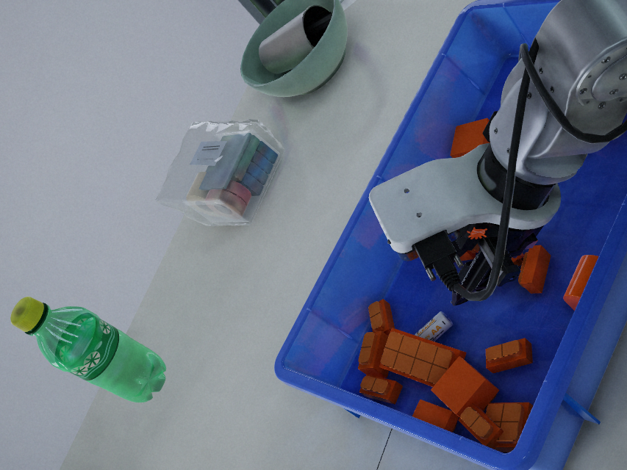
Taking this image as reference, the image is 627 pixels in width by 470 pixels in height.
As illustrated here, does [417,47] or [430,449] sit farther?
[417,47]

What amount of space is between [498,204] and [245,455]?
13.71 inches

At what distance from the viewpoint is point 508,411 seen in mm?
609

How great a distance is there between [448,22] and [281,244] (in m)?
0.280

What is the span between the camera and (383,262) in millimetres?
762

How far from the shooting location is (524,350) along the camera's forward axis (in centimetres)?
63.2

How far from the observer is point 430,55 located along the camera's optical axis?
90.8 cm

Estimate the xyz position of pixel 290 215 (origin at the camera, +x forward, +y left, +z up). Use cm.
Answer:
(92.3, 2.3, 2.0)

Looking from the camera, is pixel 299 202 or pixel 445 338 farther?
pixel 299 202

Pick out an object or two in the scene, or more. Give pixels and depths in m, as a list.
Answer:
- battery (438, 327): 0.692 m
- green soda bottle (81, 354): 0.842 m
- square orange brick (452, 393): 0.635 m
- clear package (228, 187): 0.936 m
- long orange brick (403, 353): 0.683 m
- small orange brick (540, 264): 0.660 m

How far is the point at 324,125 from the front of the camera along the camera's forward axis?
967 millimetres

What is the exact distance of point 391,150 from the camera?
0.760m

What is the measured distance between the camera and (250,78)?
1.030 m

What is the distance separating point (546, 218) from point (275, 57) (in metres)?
0.519

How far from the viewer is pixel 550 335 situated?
63.6 cm

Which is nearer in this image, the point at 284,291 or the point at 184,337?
the point at 284,291

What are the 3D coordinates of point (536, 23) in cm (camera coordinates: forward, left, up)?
(76.1, -18.7, 17.8)

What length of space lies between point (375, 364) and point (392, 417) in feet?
0.323
